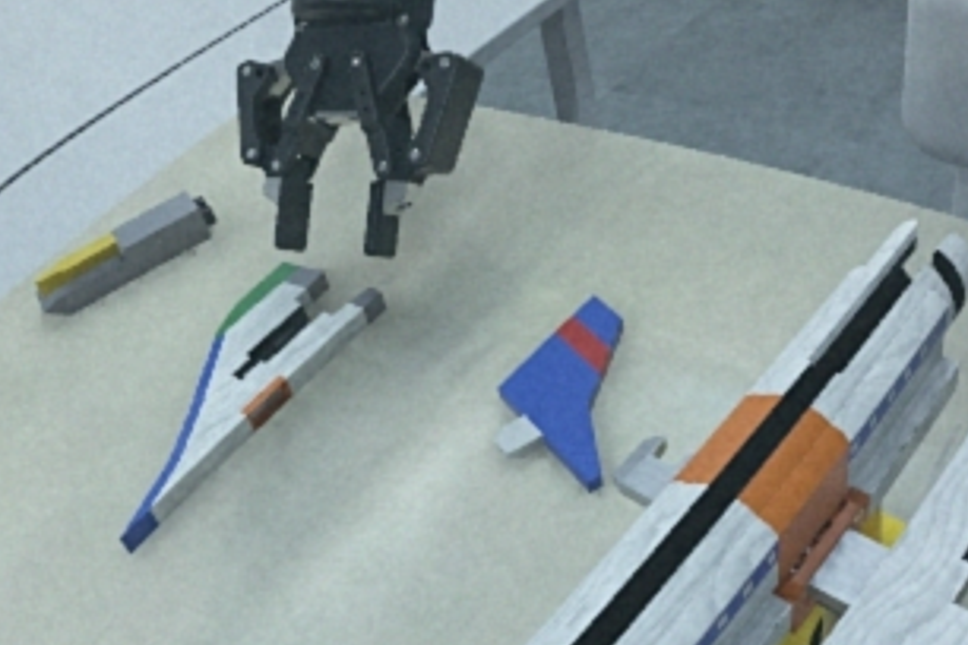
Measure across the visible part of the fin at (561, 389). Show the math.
True size: about 4.8 cm
Opposite edges: (503, 382), (597, 394)
Apparent size = sqrt((597 - 503)^2 + (394 - 382)^2) = 95 px
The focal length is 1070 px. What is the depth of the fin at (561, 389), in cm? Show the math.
Depth = focal length * true size / apparent size = 1070 * 4.8 / 95 = 54.1 cm
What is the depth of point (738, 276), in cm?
55.3
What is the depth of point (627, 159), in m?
0.65
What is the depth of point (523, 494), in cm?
48.3
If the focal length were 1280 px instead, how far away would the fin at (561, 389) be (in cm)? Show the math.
Depth = focal length * true size / apparent size = 1280 * 4.8 / 95 = 64.7 cm
